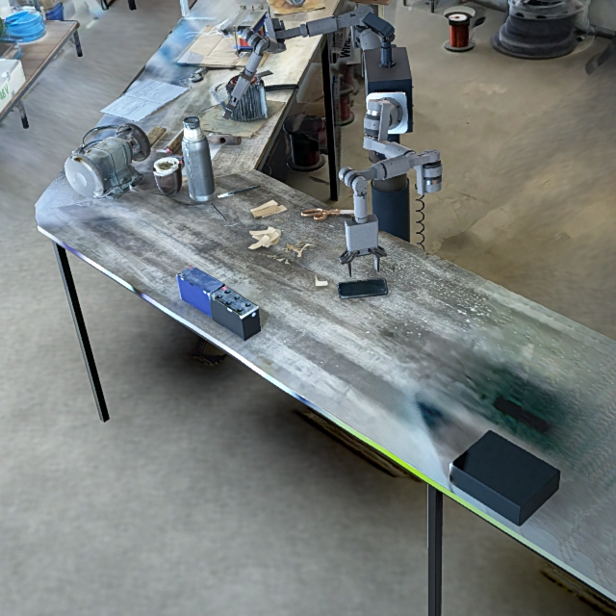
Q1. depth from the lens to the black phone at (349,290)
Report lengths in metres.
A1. 3.27 metres

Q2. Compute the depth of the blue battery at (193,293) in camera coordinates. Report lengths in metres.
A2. 3.23 metres

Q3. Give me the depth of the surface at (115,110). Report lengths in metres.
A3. 4.42 metres

